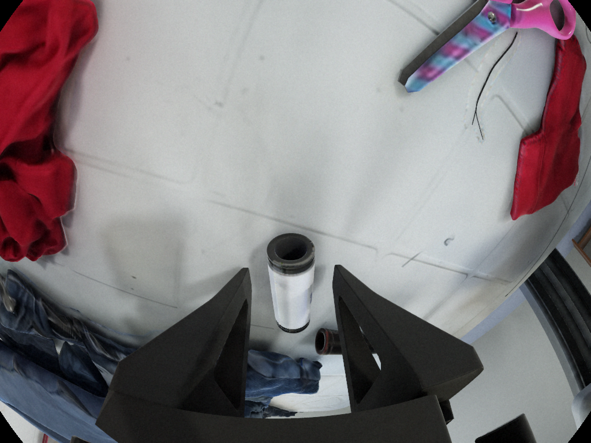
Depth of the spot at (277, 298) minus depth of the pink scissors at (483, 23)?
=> Roughly 6.0 cm.
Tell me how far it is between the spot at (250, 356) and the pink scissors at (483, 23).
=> Roughly 22.4 cm.
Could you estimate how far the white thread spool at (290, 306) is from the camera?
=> Roughly 10.6 cm.
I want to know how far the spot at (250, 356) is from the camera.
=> Roughly 15.4 cm.
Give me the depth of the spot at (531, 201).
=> Roughly 9.3 cm.
